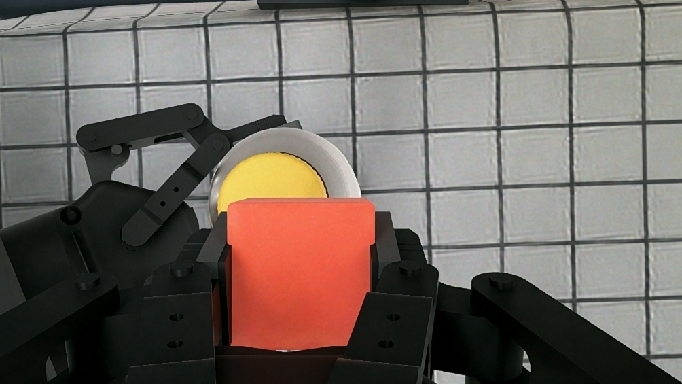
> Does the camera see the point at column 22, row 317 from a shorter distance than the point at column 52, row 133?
yes
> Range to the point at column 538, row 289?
roughly 141 millimeters
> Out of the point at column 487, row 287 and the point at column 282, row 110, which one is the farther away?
the point at column 282, row 110
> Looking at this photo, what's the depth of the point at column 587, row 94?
roughly 456 millimeters
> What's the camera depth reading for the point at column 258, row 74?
roughly 461 millimeters
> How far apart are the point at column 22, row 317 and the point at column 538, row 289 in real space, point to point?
roughly 99 millimeters
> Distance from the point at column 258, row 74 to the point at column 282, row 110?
roughly 28 millimeters
